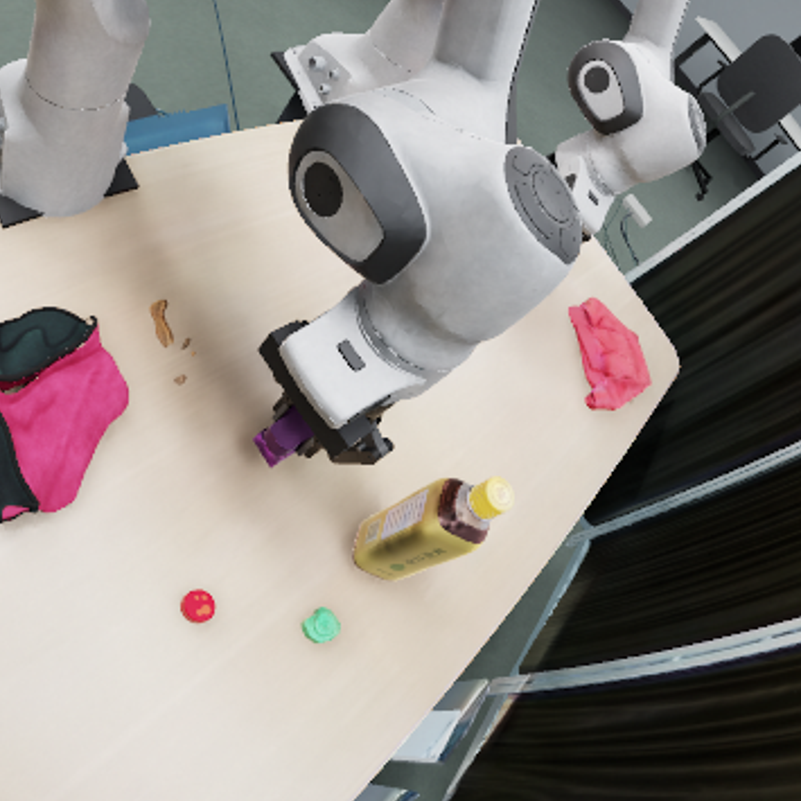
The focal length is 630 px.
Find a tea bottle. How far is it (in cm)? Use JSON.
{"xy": [409, 524], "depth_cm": 52.2}
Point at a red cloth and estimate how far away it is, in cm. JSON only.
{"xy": [601, 353], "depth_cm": 101.1}
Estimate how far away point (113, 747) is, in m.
0.371
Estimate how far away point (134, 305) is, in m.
0.567
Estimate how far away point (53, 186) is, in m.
0.513
